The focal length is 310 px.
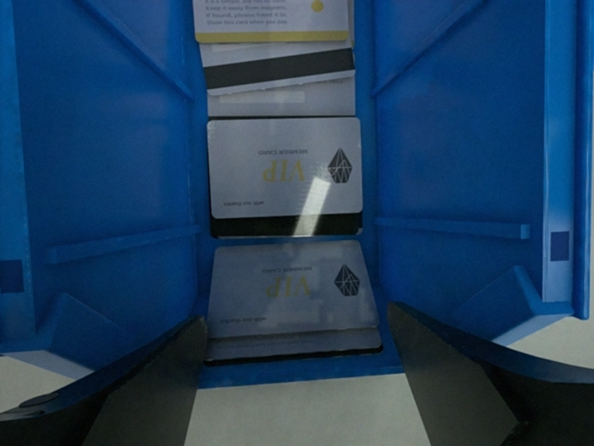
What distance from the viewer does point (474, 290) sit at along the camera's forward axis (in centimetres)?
11.2

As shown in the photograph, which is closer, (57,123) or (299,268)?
(57,123)

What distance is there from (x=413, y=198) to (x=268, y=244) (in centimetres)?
8.6

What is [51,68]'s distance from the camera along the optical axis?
0.084 metres

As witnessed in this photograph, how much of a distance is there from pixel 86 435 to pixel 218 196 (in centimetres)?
12.4

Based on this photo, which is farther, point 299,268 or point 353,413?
point 353,413

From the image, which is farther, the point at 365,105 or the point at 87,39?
the point at 365,105

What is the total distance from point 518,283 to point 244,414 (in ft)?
0.577

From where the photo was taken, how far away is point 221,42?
17.4 centimetres

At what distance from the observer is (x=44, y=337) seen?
0.077 m

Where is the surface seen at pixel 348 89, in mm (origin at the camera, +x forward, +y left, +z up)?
(185, -31, 78)

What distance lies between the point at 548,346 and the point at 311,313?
0.555 feet

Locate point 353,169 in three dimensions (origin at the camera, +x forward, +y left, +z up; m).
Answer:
(0.179, -0.032, 0.030)

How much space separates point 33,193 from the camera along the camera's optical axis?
3.05 inches

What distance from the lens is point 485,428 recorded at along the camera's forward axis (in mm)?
77

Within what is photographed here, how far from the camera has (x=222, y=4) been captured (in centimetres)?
17.3

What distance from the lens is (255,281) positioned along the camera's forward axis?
170 mm
